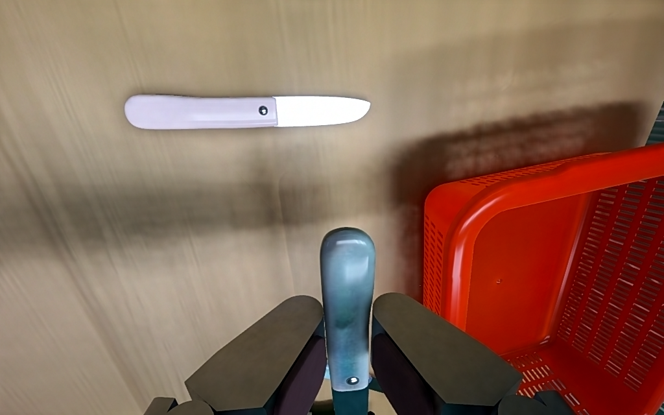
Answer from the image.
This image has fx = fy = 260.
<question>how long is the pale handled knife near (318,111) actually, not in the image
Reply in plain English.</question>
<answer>I'd say 0.168 meters.</answer>
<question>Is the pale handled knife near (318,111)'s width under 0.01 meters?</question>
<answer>No.</answer>
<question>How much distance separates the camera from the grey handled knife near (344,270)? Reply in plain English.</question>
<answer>Looks like 0.100 meters.</answer>
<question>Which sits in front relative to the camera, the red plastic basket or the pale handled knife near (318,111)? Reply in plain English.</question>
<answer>The pale handled knife, by the look of it.</answer>
